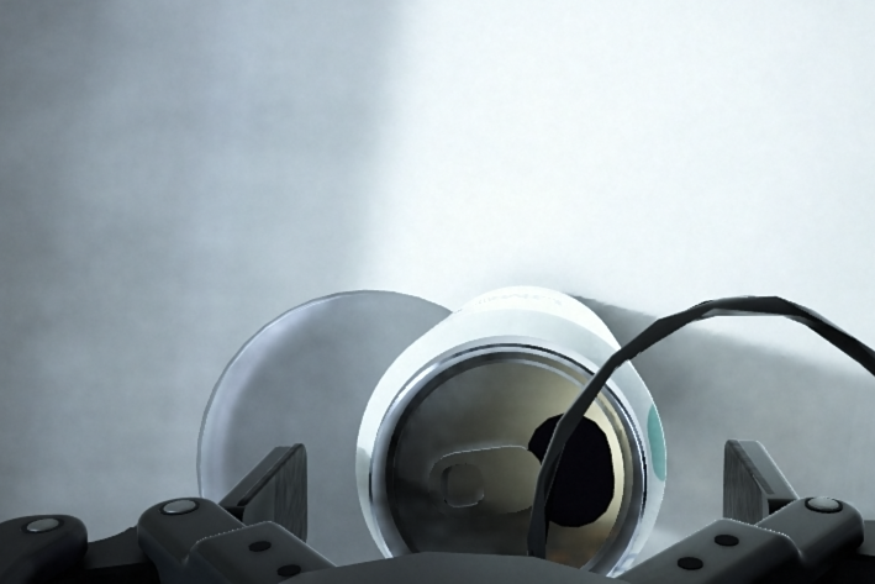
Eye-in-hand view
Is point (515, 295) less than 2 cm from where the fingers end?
No

